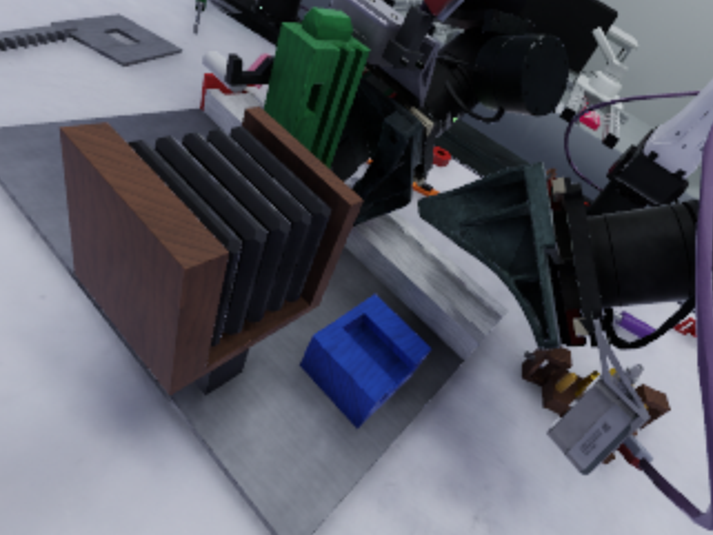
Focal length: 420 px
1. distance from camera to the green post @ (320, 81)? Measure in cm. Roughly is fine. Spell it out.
Twenty-two centimetres.
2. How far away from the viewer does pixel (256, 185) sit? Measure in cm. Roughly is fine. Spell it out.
Eighteen centimetres.
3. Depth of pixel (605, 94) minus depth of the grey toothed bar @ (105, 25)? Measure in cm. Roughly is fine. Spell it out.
Fifty-four centimetres.
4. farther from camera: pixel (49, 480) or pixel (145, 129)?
Pixel (145, 129).
